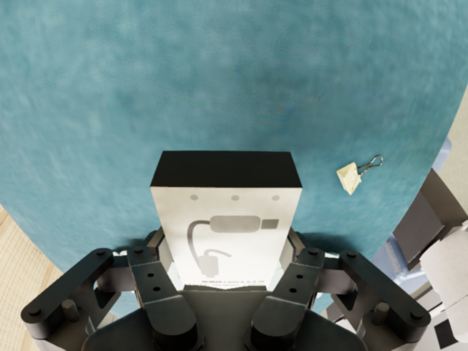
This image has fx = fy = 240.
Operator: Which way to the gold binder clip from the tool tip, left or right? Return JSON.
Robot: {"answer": "right"}
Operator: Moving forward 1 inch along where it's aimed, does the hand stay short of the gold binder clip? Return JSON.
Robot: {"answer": true}
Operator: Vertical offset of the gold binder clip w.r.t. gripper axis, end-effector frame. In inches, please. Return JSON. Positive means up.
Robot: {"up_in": 0.9}
